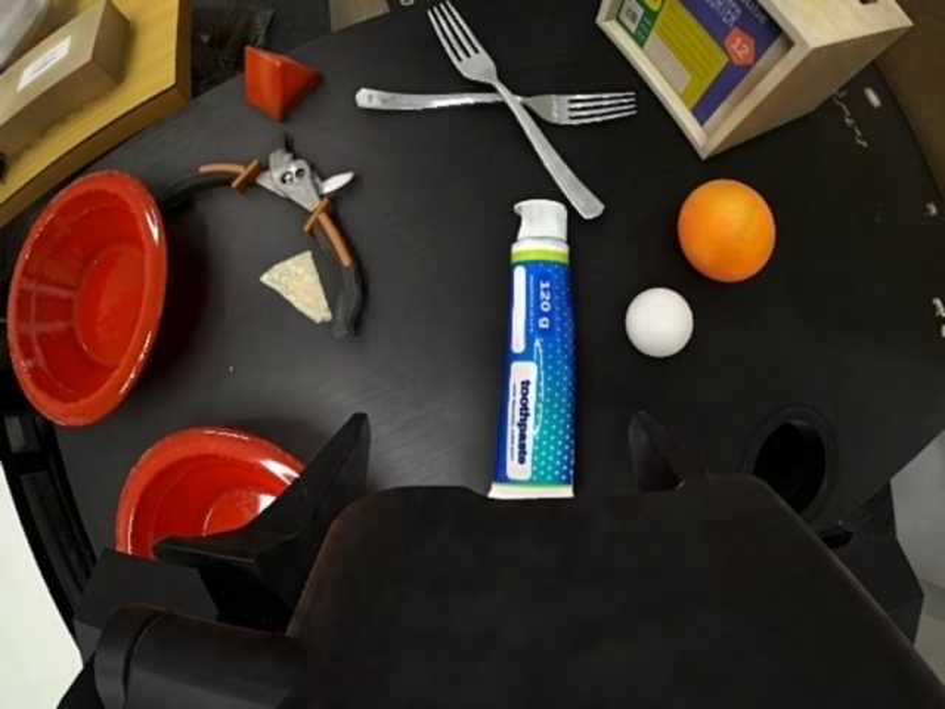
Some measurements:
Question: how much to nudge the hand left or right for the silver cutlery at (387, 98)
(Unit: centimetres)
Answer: Left by 6.7 cm.

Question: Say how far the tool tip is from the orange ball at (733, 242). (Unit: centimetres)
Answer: 17.5 cm.

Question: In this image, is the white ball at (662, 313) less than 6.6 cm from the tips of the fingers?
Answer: No.

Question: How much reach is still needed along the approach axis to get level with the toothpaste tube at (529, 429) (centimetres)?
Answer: 7.0 cm.

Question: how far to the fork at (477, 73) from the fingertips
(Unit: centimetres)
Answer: 25.2 cm.

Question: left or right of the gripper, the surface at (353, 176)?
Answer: Left.

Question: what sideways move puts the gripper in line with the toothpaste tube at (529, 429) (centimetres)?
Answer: Right by 2.1 cm.

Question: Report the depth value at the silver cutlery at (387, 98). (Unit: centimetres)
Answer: 28.5 cm.

